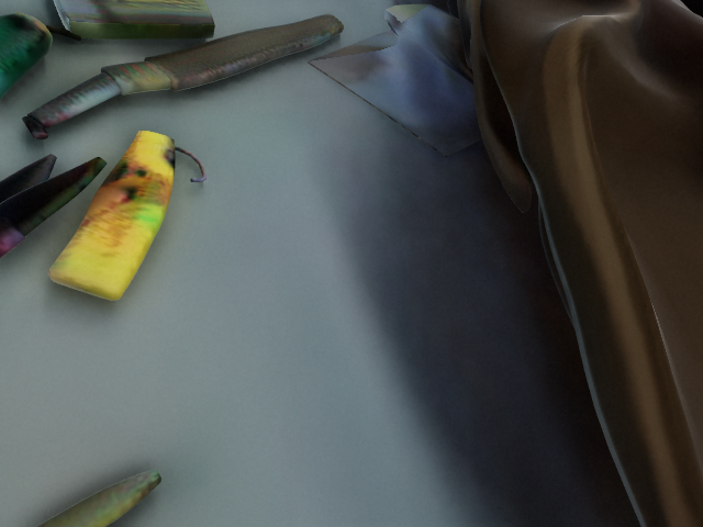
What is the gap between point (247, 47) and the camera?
21.0 cm

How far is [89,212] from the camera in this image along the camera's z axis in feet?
0.443

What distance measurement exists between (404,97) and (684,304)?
19.6cm

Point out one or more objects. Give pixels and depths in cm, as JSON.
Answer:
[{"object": "flat square sheet", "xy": [424, 38], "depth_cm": 30.6}, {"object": "yellow block", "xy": [138, 204], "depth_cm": 14.2}]

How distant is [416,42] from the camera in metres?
0.294

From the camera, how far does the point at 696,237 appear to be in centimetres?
14.1

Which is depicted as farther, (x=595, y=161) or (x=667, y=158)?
(x=667, y=158)

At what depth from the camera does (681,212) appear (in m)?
0.144

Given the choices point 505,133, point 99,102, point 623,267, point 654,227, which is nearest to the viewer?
point 623,267

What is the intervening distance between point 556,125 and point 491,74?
100 millimetres

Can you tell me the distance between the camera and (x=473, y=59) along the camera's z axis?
21.1 centimetres

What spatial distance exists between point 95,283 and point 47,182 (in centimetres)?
4.1

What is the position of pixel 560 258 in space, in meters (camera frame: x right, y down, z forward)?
(0.068, -0.002, 0.123)

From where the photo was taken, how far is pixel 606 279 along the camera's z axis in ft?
0.362

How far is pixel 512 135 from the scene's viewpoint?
18.3 centimetres

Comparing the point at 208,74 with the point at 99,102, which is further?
the point at 208,74

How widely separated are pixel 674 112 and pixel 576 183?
2.64 inches

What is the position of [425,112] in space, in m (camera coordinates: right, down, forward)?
(0.051, -0.103, 0.257)
